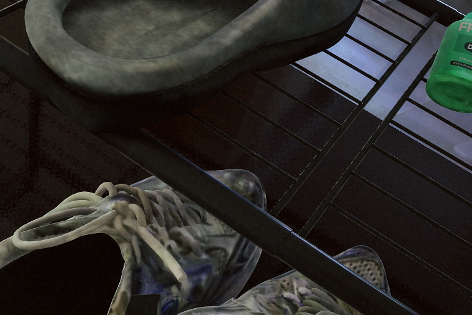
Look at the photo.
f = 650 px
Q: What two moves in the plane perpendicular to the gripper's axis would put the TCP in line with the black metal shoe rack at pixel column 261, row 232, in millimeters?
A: left by 6mm; down by 26mm
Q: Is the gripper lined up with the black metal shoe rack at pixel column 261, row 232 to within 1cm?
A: no
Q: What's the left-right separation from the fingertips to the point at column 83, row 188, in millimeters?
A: left by 122mm
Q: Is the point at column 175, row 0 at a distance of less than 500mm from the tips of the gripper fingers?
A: yes
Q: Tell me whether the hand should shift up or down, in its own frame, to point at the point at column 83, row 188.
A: down
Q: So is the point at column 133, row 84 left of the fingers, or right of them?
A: left
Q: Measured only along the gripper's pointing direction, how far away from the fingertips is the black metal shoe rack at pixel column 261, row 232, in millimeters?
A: 130mm
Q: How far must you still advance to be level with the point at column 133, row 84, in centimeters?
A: 14.1cm
